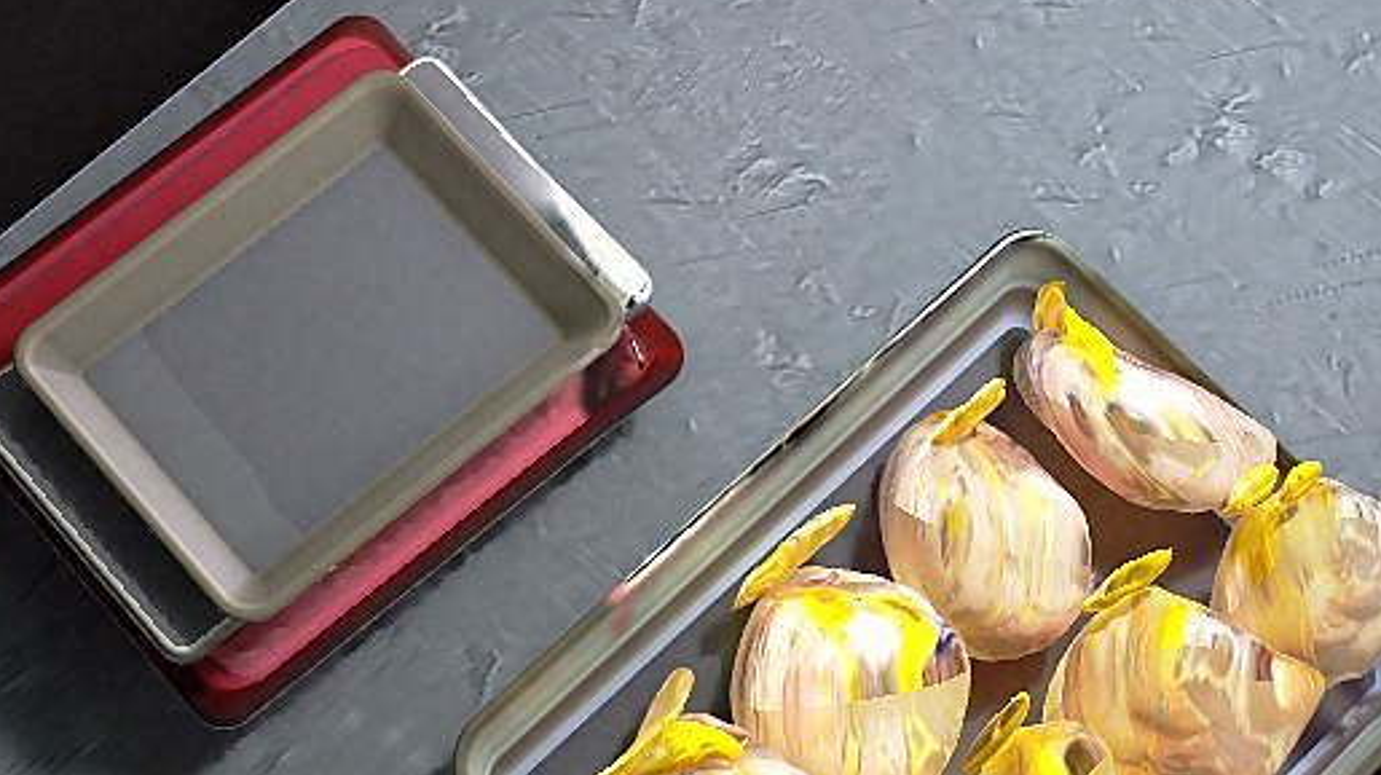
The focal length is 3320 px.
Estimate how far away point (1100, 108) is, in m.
2.021
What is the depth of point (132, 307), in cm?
180.6
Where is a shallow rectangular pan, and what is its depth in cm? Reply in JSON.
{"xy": [331, 256], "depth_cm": 183.2}
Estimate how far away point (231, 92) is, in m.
1.992
